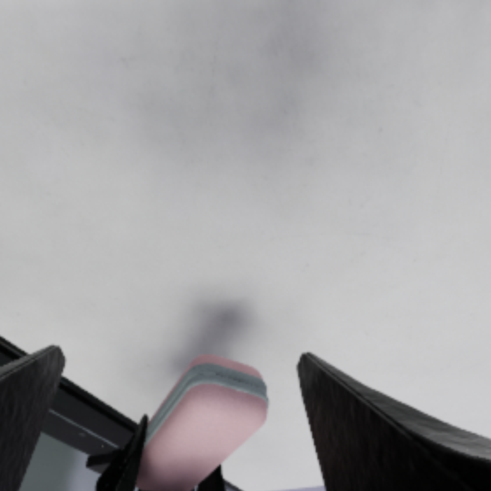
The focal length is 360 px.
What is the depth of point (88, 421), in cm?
57.0
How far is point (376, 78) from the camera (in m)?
0.210
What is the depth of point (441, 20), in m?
0.190
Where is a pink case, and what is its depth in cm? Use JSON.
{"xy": [174, 441], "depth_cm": 29.6}
